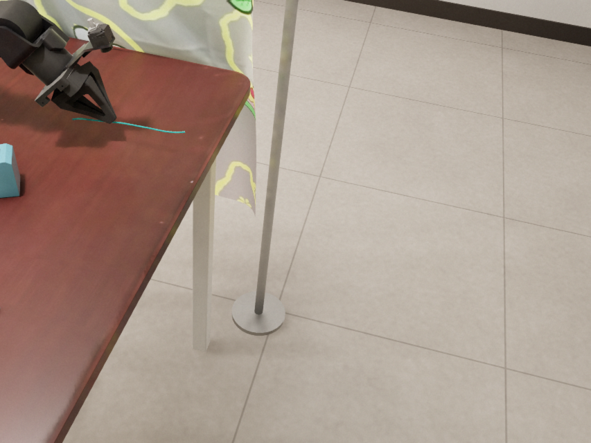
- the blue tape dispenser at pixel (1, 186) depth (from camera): 0.88 meters.
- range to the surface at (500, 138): 2.49 meters.
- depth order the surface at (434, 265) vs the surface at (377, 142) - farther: The surface at (377, 142).
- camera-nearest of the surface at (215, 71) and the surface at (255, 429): The surface at (215, 71).
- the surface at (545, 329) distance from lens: 1.82 meters.
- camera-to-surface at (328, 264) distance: 1.91 meters.
